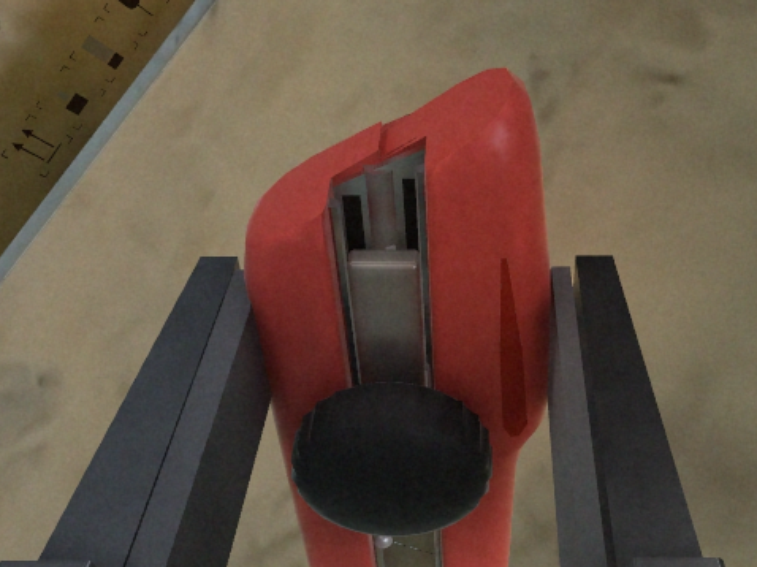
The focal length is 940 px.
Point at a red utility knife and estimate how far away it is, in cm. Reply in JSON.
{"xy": [448, 219], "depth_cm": 8.6}
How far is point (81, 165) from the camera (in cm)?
60.1
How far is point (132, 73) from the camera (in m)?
1.00
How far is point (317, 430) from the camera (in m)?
0.10
